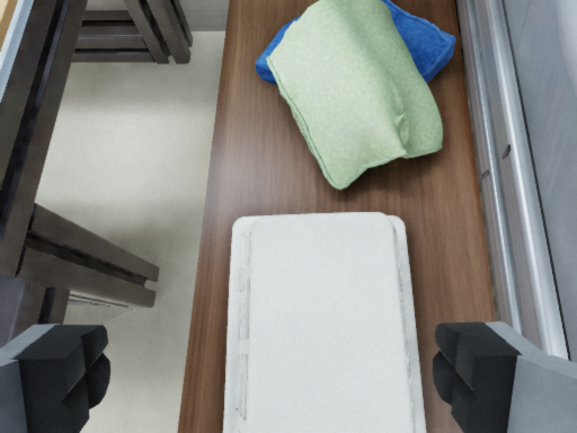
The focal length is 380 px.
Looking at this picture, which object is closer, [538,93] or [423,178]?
[538,93]

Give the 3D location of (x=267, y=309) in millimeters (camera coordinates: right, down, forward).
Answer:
(-8, 37, 152)

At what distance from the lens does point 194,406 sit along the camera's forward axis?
20.2 cm

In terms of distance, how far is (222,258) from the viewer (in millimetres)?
227

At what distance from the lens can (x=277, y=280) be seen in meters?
0.16

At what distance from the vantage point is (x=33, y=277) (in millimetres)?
196

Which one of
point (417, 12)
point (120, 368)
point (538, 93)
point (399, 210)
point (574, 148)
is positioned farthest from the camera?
point (120, 368)

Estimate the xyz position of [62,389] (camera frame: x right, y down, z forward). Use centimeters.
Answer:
(-4.3, 3.3, 7.2)

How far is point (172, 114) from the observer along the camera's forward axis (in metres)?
0.41

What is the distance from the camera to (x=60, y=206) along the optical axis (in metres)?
0.39

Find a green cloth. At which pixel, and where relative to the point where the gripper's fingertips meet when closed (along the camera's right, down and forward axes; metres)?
(392, 106), offset (0.061, -0.093, 0.118)

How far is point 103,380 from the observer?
0.09 m

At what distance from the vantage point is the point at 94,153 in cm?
40.4

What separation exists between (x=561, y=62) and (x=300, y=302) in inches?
6.41

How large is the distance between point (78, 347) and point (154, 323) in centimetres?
29.0

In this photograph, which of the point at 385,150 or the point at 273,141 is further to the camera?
the point at 273,141

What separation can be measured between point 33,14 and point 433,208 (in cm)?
24.1

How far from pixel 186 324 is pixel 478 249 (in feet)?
0.82
